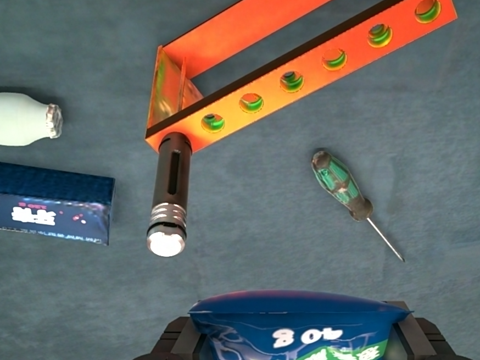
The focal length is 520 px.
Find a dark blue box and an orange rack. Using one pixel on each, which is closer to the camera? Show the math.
Dark blue box: at (54, 193), depth ≈ 41.2 cm
Orange rack: at (239, 106), depth ≈ 28.1 cm
Depths: 28.1 < 41.2
Answer: orange rack
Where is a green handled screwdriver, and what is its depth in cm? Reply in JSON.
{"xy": [335, 184], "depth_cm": 43.8}
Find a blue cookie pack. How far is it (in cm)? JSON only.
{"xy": [300, 347], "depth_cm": 13.0}
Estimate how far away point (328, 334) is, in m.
0.130
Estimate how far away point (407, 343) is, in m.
0.120
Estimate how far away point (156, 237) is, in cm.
23.6
